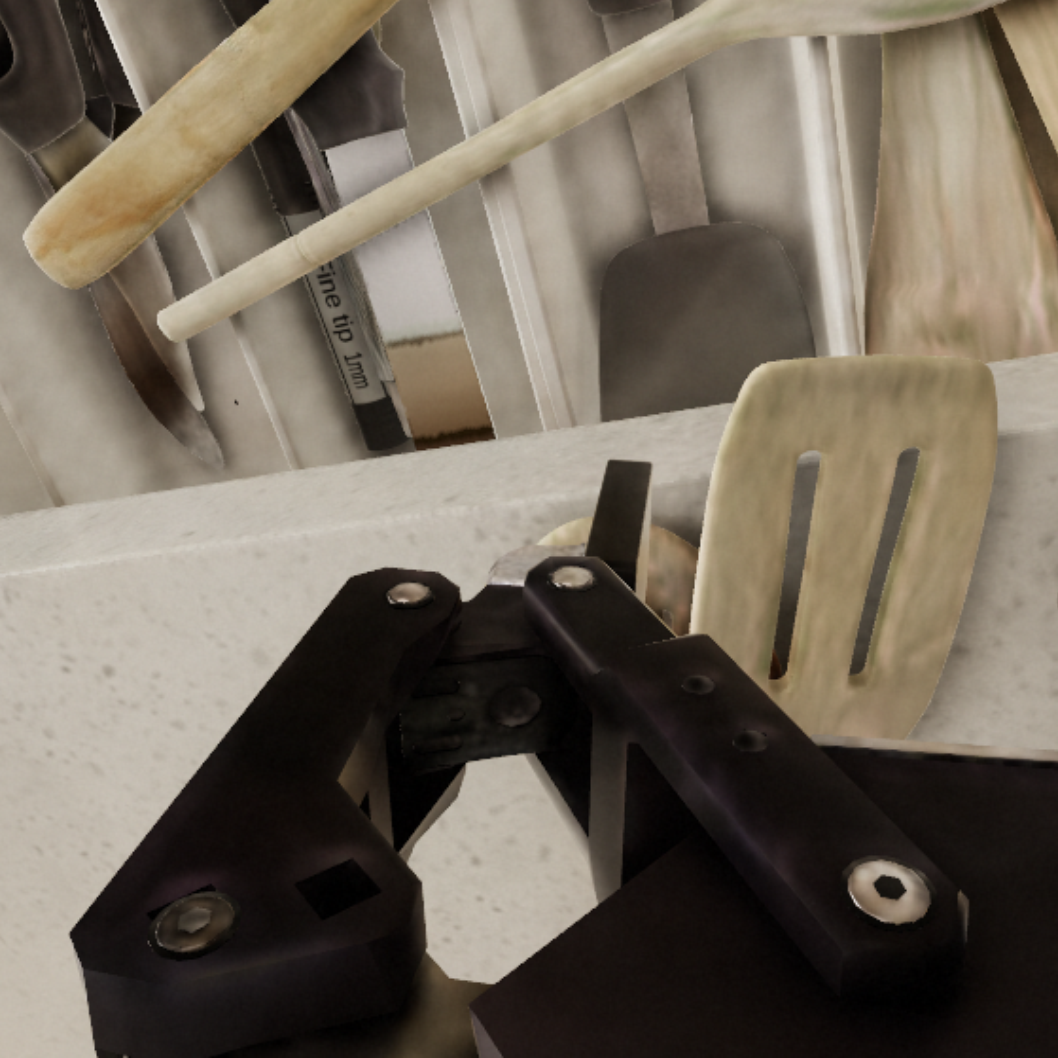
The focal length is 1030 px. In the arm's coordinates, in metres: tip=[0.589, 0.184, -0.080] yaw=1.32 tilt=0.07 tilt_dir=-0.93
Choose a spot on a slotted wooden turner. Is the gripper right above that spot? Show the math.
Slotted wooden turner: pixel (856, 453)
Going straight down, the gripper lands at: (838, 465)
Error right in the picture ≈ 0.003 m
Error up in the picture ≈ 0.002 m
Picture right, in the arm's axes = (cos(yaw), sin(yaw)) = (cos(1.32), sin(1.32)) = (0.248, 0.969)
Picture up, in the arm's axes = (-sin(yaw), cos(yaw)) = (-0.969, 0.248)
Move = error right * picture right + error up * picture up = 0.003 * (0.248, 0.969) + 0.002 * (-0.969, 0.248) = (-0.001, 0.003) m
Goal = tip + move = (0.589, 0.184) + (-0.001, 0.003) = (0.588, 0.187) m
Distance to move = sqrt((-0.001)^2 + 0.003^2) = 0.003 m
Lined up (within 0.02 m)? 0.003 < 0.02, so yes
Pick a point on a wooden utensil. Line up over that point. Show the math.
Wooden utensil: pixel (80, 212)
Going straight down, the gripper lands at: (838, 465)
Error right in the picture ≈ -0.221 m
Error up in the picture ≈ 0.004 m
Picture right, in the arm's axes = (cos(yaw), sin(yaw)) = (cos(1.32), sin(1.32)) = (0.248, 0.969)
Picture up, in the arm's axes = (-sin(yaw), cos(yaw)) = (-0.969, 0.248)
Move = error right * picture right + error up * picture up = -0.221 * (0.248, 0.969) + 0.004 * (-0.969, 0.248) = (-0.059, -0.213) m
Goal = tip + move = (0.589, 0.184) + (-0.059, -0.213) = (0.530, -0.029) m
Distance to move = sqrt((-0.059)^2 + (-0.213)^2) = 0.221 m
Lined up to begin with (within 0.02 m)? 0.221 >= 0.02, so no
